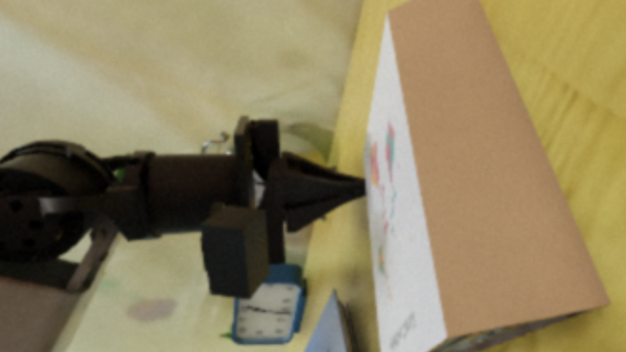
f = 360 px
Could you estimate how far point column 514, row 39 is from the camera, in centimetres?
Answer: 13.3 cm
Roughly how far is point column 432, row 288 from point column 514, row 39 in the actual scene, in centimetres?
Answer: 10.6 cm
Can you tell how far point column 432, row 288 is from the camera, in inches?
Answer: 4.5 in
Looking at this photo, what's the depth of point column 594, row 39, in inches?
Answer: 3.7 in
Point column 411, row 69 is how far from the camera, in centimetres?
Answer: 16.8 cm
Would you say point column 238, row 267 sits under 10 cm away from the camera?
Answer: no
